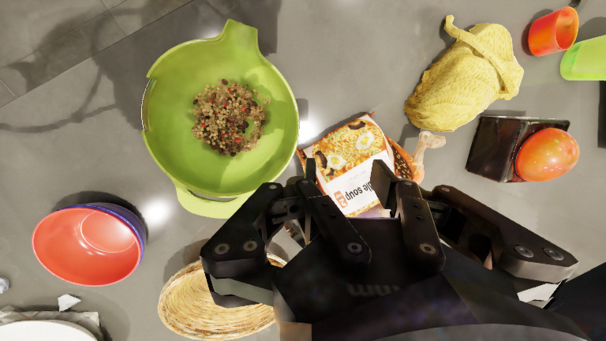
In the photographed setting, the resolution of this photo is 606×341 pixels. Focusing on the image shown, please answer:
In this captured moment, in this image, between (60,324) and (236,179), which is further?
(60,324)

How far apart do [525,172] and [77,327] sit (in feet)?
2.699

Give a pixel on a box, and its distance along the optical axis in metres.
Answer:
[536,151], 0.332 metres

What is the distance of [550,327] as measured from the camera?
42 millimetres

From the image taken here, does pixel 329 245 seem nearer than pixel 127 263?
Yes

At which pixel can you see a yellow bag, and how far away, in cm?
(453, 98), 31.1 cm

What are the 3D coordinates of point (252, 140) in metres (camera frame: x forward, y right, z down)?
(0.348, -0.081, -0.049)

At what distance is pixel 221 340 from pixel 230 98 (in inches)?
16.78

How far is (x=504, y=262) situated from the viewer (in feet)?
0.271

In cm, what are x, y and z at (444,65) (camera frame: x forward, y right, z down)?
(33.6, 22.0, -16.2)

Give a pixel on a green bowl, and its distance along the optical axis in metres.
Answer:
(184, 82), 0.292 metres

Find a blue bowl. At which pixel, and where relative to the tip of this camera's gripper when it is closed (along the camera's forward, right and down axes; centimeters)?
(136,224), offset (16.6, -29.4, 8.7)

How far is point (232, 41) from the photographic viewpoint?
0.259 meters

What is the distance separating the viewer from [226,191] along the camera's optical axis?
306 mm

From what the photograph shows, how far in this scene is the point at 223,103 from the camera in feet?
1.056

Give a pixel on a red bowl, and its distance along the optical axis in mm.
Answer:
(85, 237), 363 mm

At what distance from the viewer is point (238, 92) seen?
1.075ft

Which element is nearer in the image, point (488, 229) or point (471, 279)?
point (471, 279)

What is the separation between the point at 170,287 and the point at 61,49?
1358 mm

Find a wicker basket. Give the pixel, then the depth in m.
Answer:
(204, 313), 0.414 m

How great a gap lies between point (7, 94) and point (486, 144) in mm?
1876

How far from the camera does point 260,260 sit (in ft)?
0.264

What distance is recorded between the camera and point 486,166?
397mm
